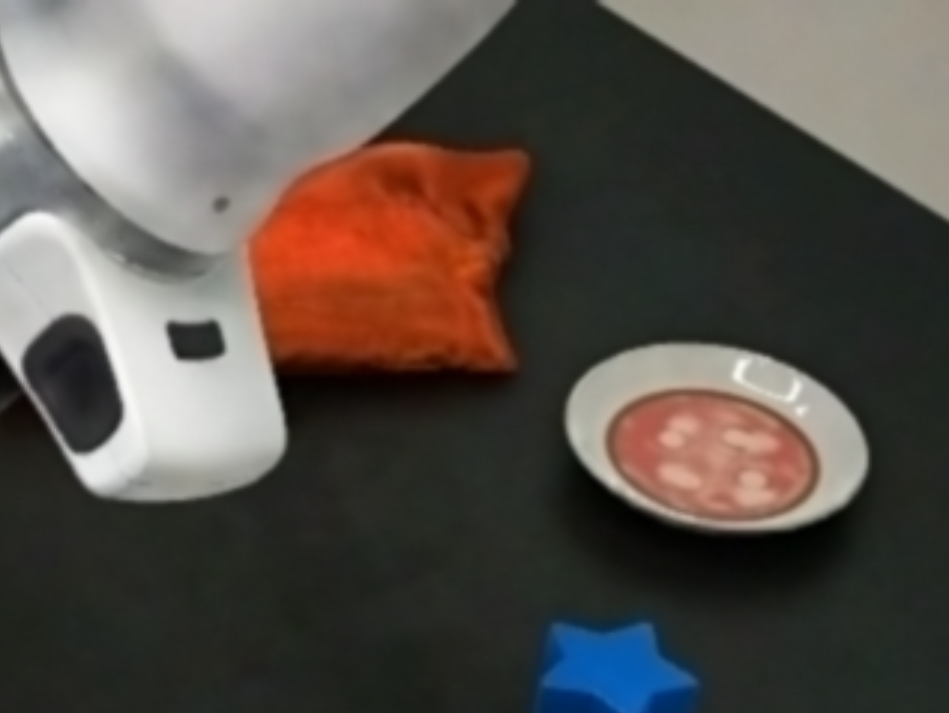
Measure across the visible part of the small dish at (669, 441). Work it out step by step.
True size ≈ 8.9 cm
Opposite edges: (568, 440), (865, 440)
Size in pixels = 865 - 568 = 297 px
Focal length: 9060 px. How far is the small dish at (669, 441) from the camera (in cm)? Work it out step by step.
Depth = focal length × true size / size in pixels = 9060 × 8.9 / 297 = 271.5 cm
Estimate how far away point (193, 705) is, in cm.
249.5
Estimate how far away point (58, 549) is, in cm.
254.1
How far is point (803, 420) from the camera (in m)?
2.62
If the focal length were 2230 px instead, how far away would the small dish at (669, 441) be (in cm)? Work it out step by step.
Depth = focal length × true size / size in pixels = 2230 × 8.9 / 297 = 66.8 cm
